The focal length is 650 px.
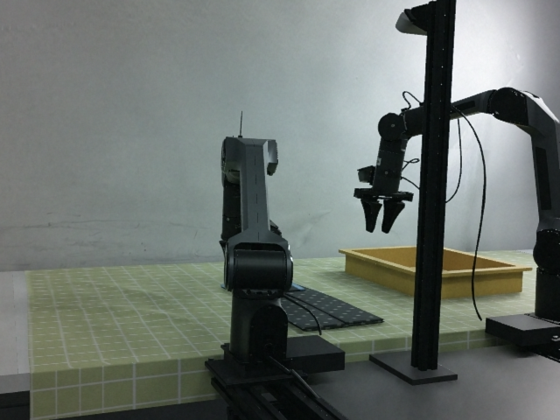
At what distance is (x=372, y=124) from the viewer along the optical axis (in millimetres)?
1986

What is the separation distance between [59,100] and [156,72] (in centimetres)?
25.5

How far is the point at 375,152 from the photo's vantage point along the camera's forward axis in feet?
6.563

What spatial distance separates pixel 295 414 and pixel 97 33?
1149 mm

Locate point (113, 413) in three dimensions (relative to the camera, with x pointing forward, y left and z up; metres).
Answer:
(1.747, 0.445, -0.544)

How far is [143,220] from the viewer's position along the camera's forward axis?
173.0cm

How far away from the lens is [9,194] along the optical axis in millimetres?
1592

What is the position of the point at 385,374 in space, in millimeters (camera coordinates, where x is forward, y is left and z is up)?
(1028, -166, -258)

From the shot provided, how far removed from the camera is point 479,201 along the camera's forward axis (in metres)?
2.181

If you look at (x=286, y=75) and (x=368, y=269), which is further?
(x=286, y=75)

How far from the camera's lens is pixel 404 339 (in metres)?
1.129

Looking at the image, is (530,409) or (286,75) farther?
(286,75)

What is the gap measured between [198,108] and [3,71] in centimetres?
48.8

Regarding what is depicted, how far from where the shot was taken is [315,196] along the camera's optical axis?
6.333 feet

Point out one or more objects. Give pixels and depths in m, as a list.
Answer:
- tub (401, 274): 1.487 m

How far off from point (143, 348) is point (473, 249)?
1.458 meters

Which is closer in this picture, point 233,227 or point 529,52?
point 233,227

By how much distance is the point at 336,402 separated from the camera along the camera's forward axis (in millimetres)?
902
